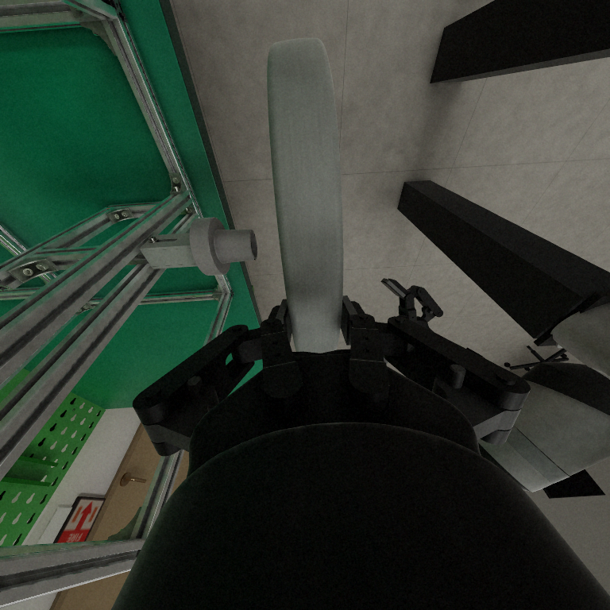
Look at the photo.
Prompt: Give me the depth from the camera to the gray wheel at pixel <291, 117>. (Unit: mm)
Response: 102 mm.

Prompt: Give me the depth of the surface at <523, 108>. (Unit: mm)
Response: 915 mm.

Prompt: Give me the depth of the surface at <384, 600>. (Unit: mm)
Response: 16 mm.

